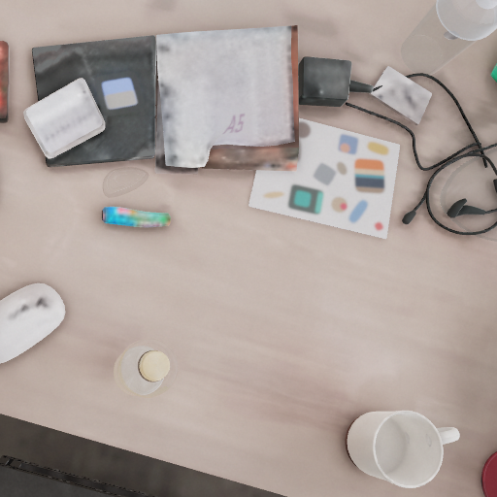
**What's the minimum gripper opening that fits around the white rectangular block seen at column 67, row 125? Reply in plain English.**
The white rectangular block seen at column 67, row 125 is approximately 3.7 inches in width.

